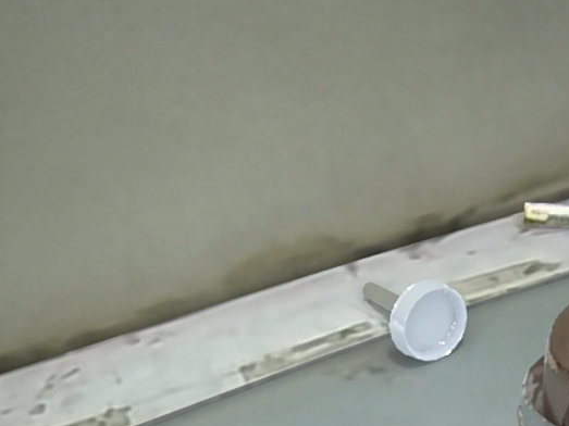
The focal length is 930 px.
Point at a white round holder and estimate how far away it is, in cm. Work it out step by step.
Pixel: (422, 309)
Edge pixels: (413, 284), (417, 358)
Apparent size = √((417 - 413)² + (358 - 284)²) = 74 px
Real size ≈ 4.9 cm
Depth = focal length × real size / apparent size = 930 × 4.9 / 74 = 61.6 cm
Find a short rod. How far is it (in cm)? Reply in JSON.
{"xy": [539, 216], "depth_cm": 73.6}
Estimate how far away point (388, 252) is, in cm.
73.2
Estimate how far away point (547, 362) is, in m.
0.296
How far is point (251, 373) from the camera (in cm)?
62.3
